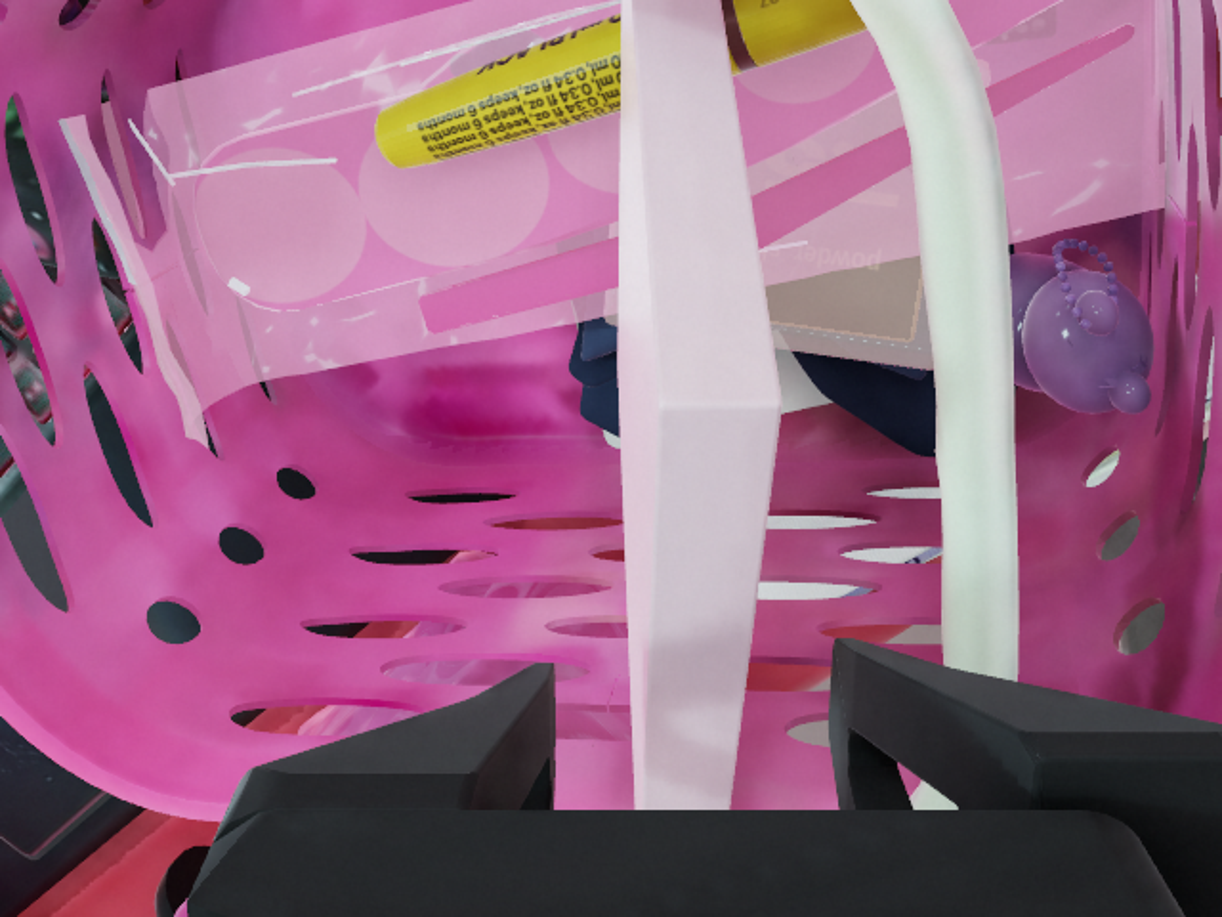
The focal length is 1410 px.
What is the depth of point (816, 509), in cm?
31.3
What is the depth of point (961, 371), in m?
0.172
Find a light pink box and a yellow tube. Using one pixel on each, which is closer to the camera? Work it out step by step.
Light pink box: pixel (669, 405), depth ≈ 14.6 cm
Yellow tube: pixel (548, 79), depth ≈ 26.2 cm
Comparison: 14.6 < 26.2
Closer: light pink box
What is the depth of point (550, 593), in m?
0.381
